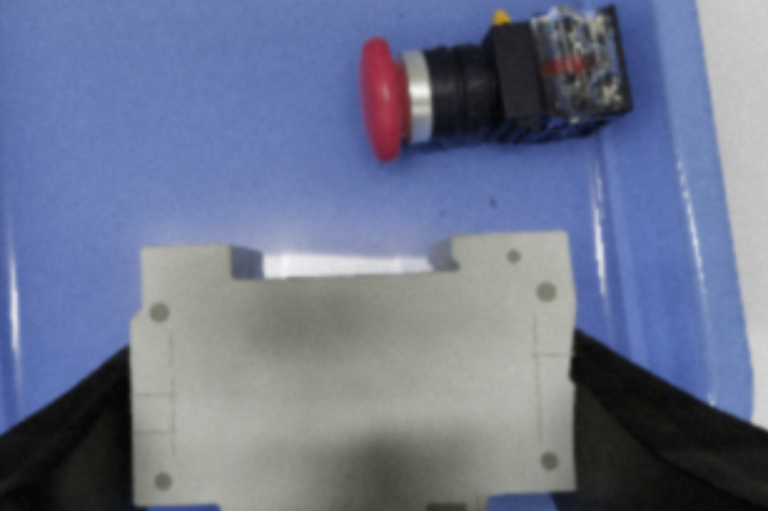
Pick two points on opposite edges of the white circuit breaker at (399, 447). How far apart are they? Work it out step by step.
Real size ≈ 7.1 cm
Opposite edges: (132, 458), (573, 441)
Size in the image = √((573 - 132)² + (458 - 441)²) = 441 px
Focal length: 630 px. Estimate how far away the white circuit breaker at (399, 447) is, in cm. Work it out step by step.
Depth = focal length · real size / size in the image = 630 · 7.1 / 441 = 10.1 cm
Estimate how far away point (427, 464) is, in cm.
10.1
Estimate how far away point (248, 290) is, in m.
0.102
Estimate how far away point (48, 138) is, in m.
0.223
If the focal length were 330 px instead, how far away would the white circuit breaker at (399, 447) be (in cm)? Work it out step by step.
Depth = focal length · real size / size in the image = 330 · 7.1 / 441 = 5.3 cm
